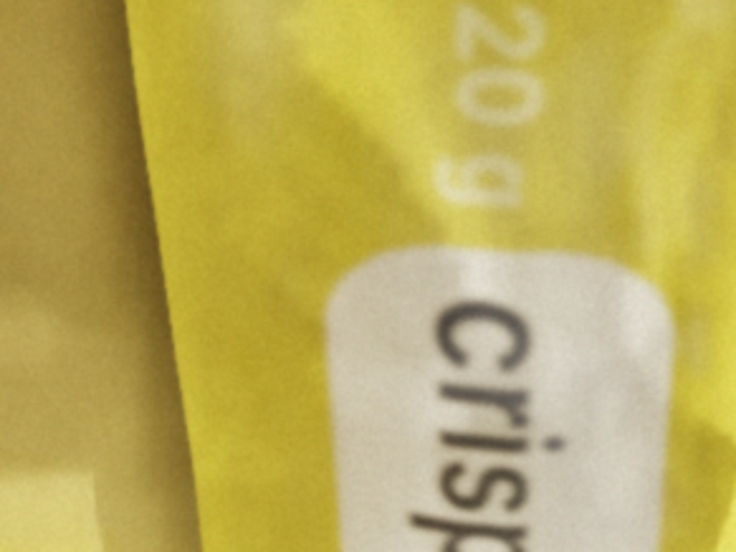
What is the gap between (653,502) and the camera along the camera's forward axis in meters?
0.119

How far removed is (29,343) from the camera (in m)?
0.134

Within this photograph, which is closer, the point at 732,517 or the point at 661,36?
the point at 661,36

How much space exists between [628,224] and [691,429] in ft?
0.058

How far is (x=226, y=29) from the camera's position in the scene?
0.103m

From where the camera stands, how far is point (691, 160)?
0.105m

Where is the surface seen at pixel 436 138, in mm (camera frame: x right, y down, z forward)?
(4, -8, 103)

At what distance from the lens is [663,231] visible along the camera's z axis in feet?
0.350

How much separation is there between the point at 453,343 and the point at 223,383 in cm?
1.9

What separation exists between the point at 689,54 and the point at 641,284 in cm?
1.5

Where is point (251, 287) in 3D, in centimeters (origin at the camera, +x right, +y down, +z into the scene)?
(-0.7, 0.1, 11.5)

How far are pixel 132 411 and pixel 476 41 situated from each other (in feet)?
0.164

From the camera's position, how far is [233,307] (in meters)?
0.117

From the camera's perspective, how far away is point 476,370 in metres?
0.111

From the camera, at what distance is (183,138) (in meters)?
0.110

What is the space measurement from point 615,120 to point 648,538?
33 mm

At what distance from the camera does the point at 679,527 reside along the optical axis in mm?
122

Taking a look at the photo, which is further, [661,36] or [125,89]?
[125,89]

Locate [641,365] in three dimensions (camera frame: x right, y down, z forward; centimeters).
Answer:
(1.7, 0.5, 11.1)
